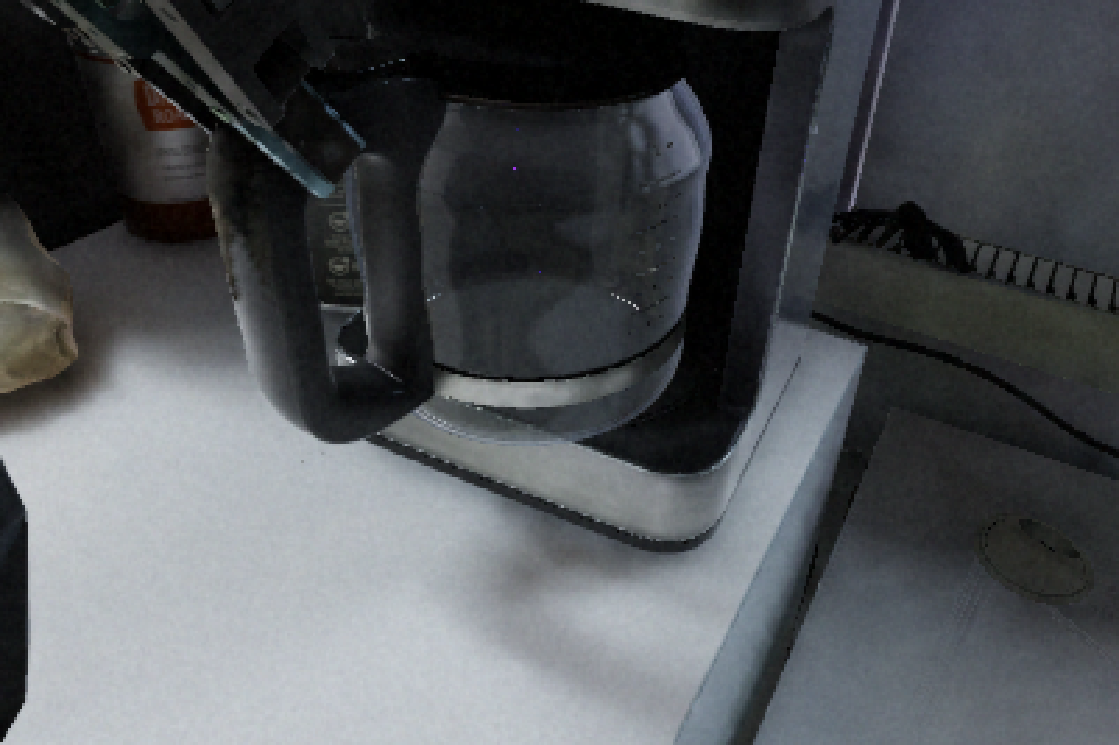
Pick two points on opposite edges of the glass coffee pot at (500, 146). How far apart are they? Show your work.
Physical size ≈ 16.9 cm
Opposite edges: (212, 207), (702, 215)
Size in the image = √((702 - 212)² + (215 - 207)²) = 490 px
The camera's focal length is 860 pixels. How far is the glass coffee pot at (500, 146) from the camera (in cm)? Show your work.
Depth = focal length × physical size / size in the image = 860 × 16.9 / 490 = 29.7 cm
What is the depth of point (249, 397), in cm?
44.3
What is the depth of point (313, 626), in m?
0.335
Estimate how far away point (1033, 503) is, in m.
0.608
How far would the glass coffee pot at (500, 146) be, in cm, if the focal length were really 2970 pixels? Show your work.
Depth = focal length × physical size / size in the image = 2970 × 16.9 / 490 = 102.4 cm
